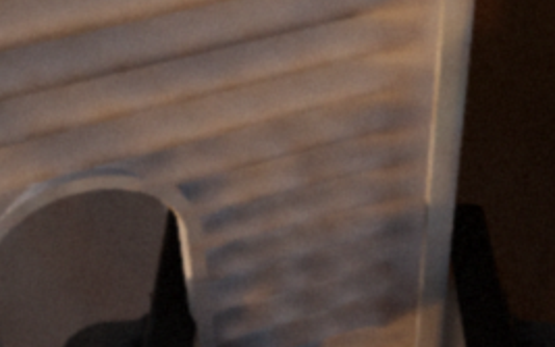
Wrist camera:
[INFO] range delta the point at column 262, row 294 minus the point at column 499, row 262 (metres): -0.161
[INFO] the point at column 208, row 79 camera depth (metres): 0.124
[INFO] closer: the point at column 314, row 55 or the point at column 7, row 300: point at column 314, row 55
